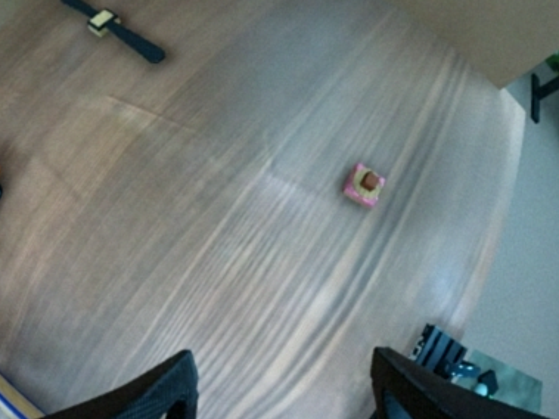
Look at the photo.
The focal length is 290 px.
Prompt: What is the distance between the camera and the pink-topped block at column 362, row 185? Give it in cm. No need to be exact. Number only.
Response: 26

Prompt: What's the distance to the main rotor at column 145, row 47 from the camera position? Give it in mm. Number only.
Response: 263

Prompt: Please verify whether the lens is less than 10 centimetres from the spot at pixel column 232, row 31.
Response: No.

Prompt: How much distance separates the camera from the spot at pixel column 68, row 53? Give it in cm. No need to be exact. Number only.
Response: 27

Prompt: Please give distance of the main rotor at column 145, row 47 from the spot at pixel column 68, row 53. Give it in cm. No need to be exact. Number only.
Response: 12

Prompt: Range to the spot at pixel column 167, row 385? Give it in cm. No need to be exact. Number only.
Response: 6

